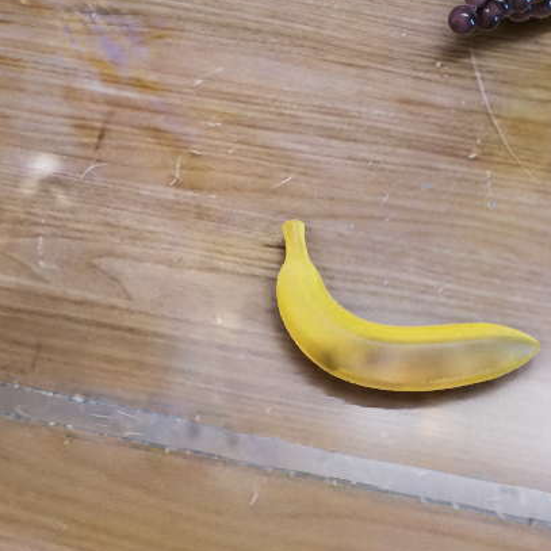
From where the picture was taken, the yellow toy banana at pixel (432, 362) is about 67.7 cm away.
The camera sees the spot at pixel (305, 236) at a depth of 75.2 cm.
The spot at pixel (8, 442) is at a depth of 71.1 cm.
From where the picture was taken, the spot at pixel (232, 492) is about 69.2 cm away.
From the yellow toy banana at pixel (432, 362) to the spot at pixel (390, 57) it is 23.8 cm.
